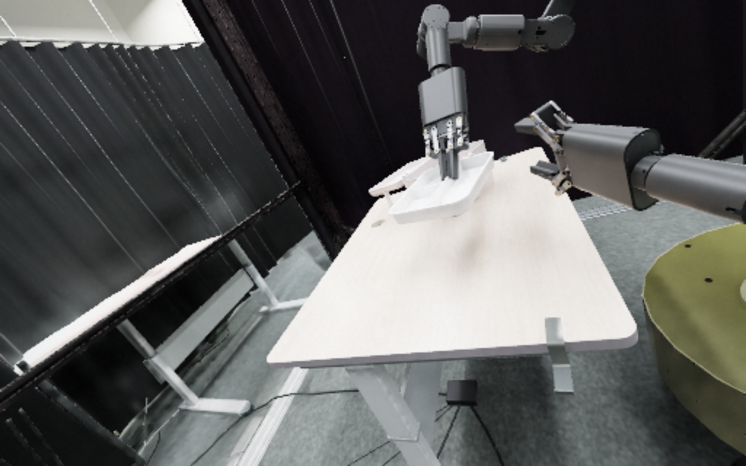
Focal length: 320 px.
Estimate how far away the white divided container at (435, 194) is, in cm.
58.1
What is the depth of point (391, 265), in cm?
74.0
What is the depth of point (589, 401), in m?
0.894
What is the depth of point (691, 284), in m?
0.673
